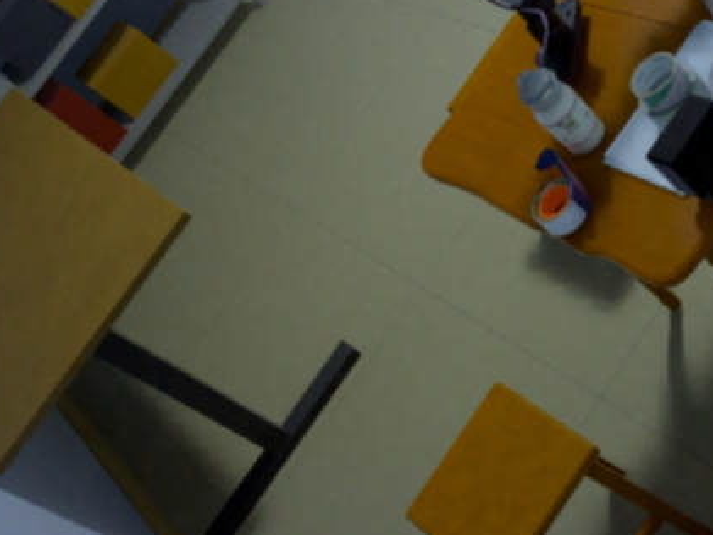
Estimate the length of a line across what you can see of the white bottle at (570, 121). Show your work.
Physical span ≈ 7.4 cm
Endpoints: (557, 137), (585, 105)
Span in pixels = √((585 − 557)² + (137 − 105)²) = 43 px
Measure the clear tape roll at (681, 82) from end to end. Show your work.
Physical span ≈ 8.8 cm
Endpoints: (640, 101), (679, 62)
Span in pixels = √((679 − 640)² + (101 − 62)²) = 55 px
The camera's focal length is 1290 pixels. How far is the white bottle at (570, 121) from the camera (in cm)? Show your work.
Depth = focal length × physical span / span in pixels = 1290 × 7.4 / 43 = 222.0 cm
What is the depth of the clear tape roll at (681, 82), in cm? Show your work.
Depth = focal length × physical span / span in pixels = 1290 × 8.8 / 55 = 206.4 cm
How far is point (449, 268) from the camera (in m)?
3.560
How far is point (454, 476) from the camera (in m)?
2.489
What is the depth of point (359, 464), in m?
3.365
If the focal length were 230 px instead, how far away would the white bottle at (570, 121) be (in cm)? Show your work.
Depth = focal length × physical span / span in pixels = 230 × 7.4 / 43 = 39.6 cm
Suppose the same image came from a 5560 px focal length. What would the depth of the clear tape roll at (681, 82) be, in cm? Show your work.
Depth = focal length × physical span / span in pixels = 5560 × 8.8 / 55 = 889.6 cm
